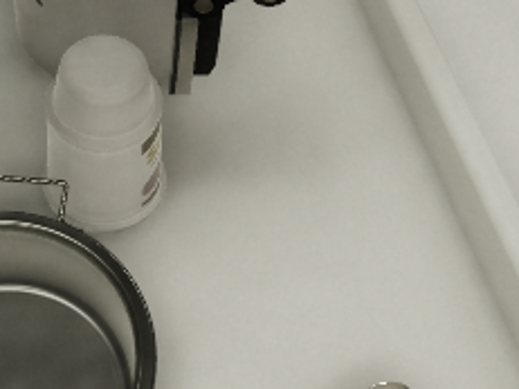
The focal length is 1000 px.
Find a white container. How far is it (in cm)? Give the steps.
Position in the image: (117, 160)
Opposite edges: (47, 134), (161, 134)
Size in the image = 161 − 47 = 114 px
Real size ≈ 3.8 cm
Depth = focal length × real size ÷ size in the image = 1000 × 3.8 ÷ 114 = 33.3 cm
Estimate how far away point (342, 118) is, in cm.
40.4
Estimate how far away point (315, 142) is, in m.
0.395
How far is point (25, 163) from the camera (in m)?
0.379
